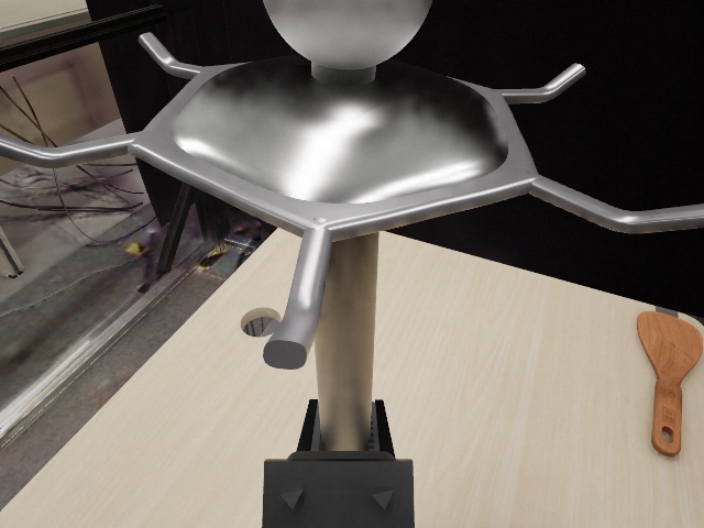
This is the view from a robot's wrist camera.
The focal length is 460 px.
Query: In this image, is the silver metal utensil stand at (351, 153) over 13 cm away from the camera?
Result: nope
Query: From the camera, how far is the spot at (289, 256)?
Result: about 68.6 cm
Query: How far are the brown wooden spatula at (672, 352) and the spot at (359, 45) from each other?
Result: about 62.6 cm
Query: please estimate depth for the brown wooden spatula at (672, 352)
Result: about 55.3 cm
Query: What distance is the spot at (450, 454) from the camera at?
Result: about 45.5 cm
